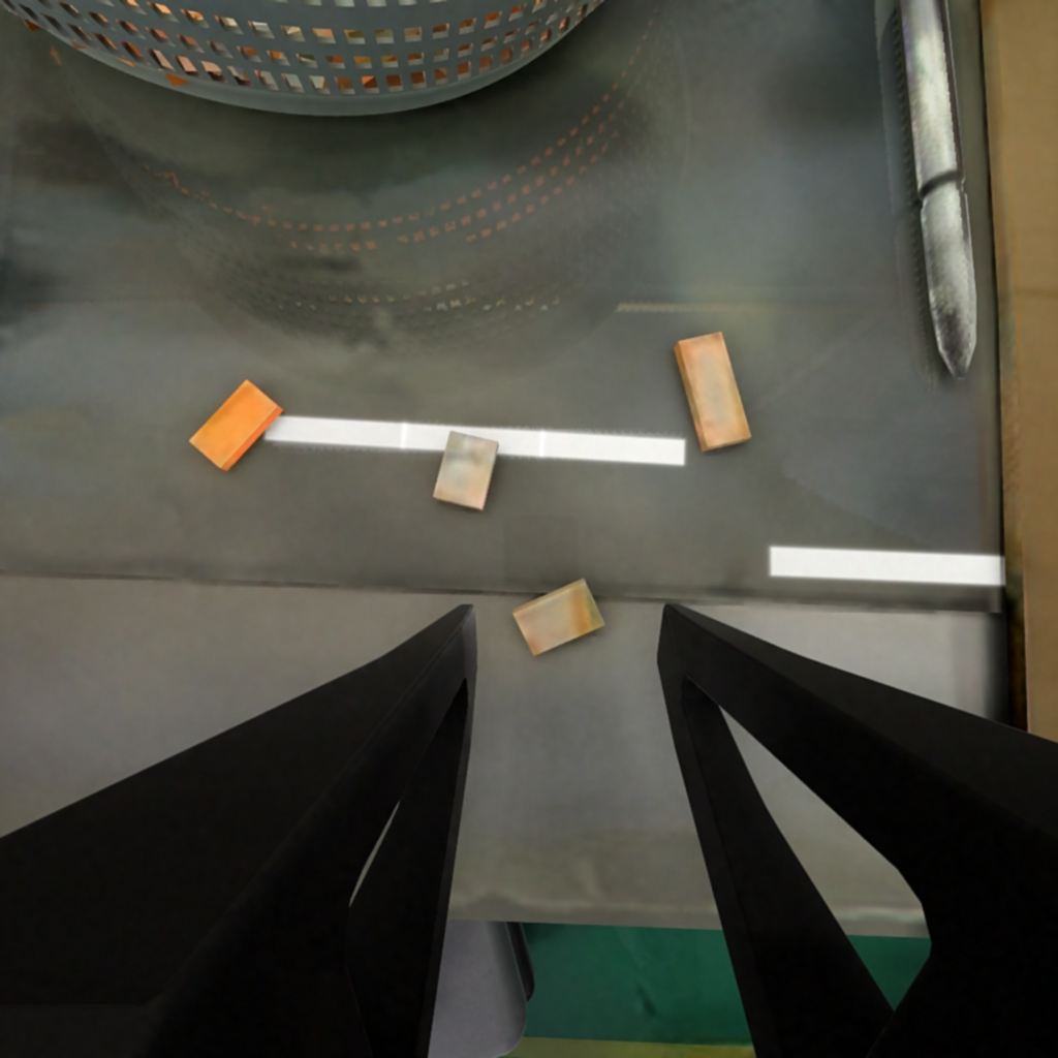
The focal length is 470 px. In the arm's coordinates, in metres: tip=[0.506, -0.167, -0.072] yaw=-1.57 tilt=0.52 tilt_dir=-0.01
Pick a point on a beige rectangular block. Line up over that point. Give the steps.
Beige rectangular block: pixel (557, 622)
Where the gripper would land: (560, 621)
Gap right in the image ≈ -0.001 m
Gap up in the image ≈ 0.000 m
Image right, in the arm's axes = (cos(yaw), sin(yaw)) = (cos(-1.57), sin(-1.57)) = (0.001, -1.000)
Image up, in the arm's axes = (-sin(yaw), cos(yaw)) = (1.000, 0.001)
Move = gap right × image right + gap up × image up = -0.001 × (0.001, -1.000) + 0.000 × (1.000, 0.001) = (0.000, 0.001) m
New position = tip + move = (0.506, -0.167) + (0.000, 0.001) = (0.506, -0.166) m
Distance to move = √(0.000² + 0.001²) = 0.001 m
Already lined up (within 0.02 m)? 0.001 < 0.02, so yes
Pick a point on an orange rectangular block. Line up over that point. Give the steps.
Orange rectangular block: pixel (240, 422)
Where the gripper would land: (560, 621)
Gap right in the image ≈ -0.080 m
Gap up in the image ≈ 0.050 m
Image right, in the arm's axes = (cos(yaw), sin(yaw)) = (cos(-1.57), sin(-1.57)) = (0.001, -1.000)
Image up, in the arm's axes = (-sin(yaw), cos(yaw)) = (1.000, 0.001)
Move = gap right × image right + gap up × image up = -0.080 × (0.001, -1.000) + 0.050 × (1.000, 0.001) = (0.050, 0.080) m
New position = tip + move = (0.506, -0.167) + (0.050, 0.080) = (0.556, -0.087) m
Distance to move = √(0.050² + 0.080²) = 0.094 m
Already lined up (within 0.02 m)? 0.094 ≥ 0.02, so no
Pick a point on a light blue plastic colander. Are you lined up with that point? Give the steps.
Light blue plastic colander: pixel (545, 24)
Where the gripper would land: (560, 621)
Gap right in the image ≈ -0.004 m
Gap up in the image ≈ 0.134 m
Image right, in the arm's axes = (cos(yaw), sin(yaw)) = (cos(-1.57), sin(-1.57)) = (0.001, -1.000)
Image up, in the arm's axes = (-sin(yaw), cos(yaw)) = (1.000, 0.001)
Move = gap right × image right + gap up × image up = -0.004 × (0.001, -1.000) + 0.134 × (1.000, 0.001) = (0.134, 0.004) m
New position = tip + move = (0.506, -0.167) + (0.134, 0.004) = (0.640, -0.163) m
Distance to move = √(0.134² + 0.004²) = 0.134 m
Lined up (within 0.02 m)? 0.134 ≥ 0.02, so no
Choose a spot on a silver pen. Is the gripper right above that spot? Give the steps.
Silver pen: pixel (930, 69)
Where the gripper would land: (560, 621)
Gap right in the image ≈ 0.098 m
Gap up in the image ≈ 0.143 m
Image right, in the arm's axes = (cos(yaw), sin(yaw)) = (cos(-1.57), sin(-1.57)) = (0.001, -1.000)
Image up, in the arm's axes = (-sin(yaw), cos(yaw)) = (1.000, 0.001)
Move = gap right × image right + gap up × image up = 0.098 × (0.001, -1.000) + 0.143 × (1.000, 0.001) = (0.143, -0.098) m
New position = tip + move = (0.506, -0.167) + (0.143, -0.098) = (0.649, -0.265) m
Distance to move = √(0.143² + (-0.098)²) = 0.173 m
Lined up (within 0.02 m)? 0.173 ≥ 0.02, so no
